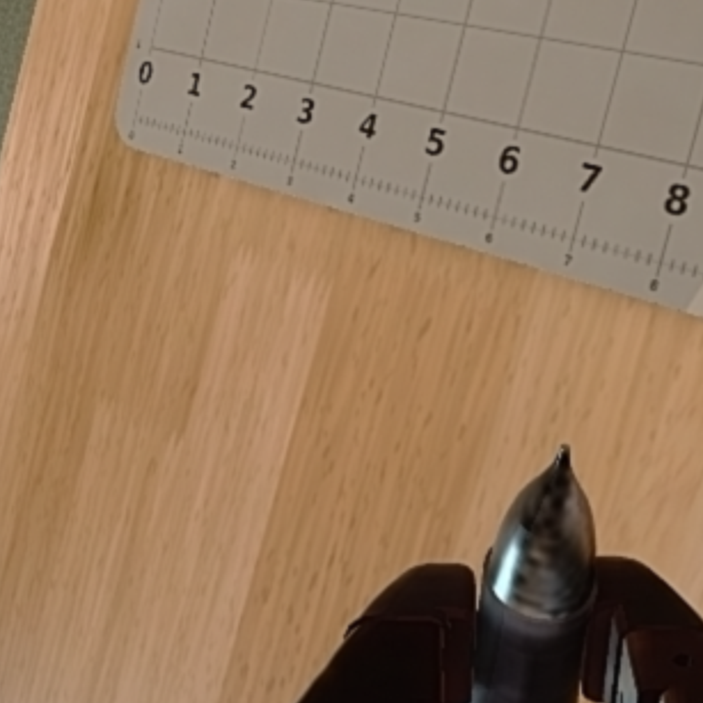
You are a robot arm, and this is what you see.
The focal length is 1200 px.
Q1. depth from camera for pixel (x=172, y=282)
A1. roughly 41.1 centimeters

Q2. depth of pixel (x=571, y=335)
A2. roughly 32.0 centimeters

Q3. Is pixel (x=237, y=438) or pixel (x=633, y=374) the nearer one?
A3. pixel (x=633, y=374)

